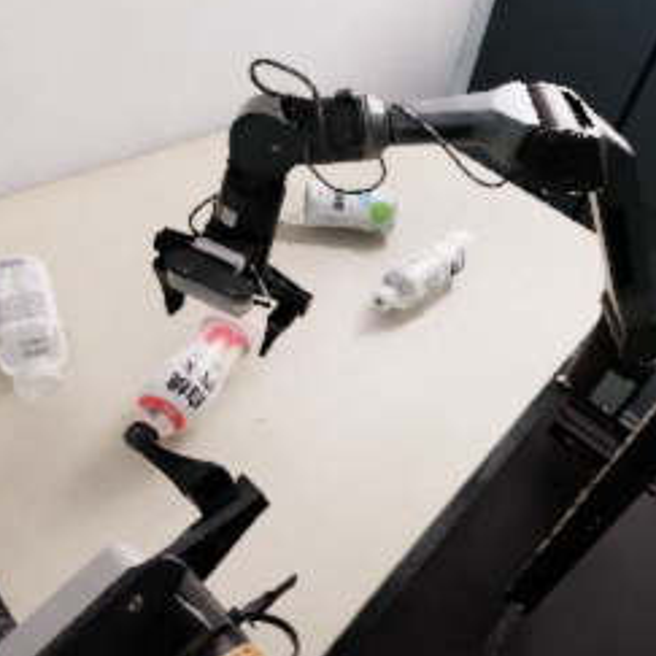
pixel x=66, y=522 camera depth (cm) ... 62
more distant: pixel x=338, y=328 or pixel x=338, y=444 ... pixel x=338, y=328
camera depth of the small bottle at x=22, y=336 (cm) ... 69
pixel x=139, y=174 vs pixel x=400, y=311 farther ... pixel x=139, y=174
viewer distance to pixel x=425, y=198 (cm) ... 110
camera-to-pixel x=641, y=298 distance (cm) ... 64
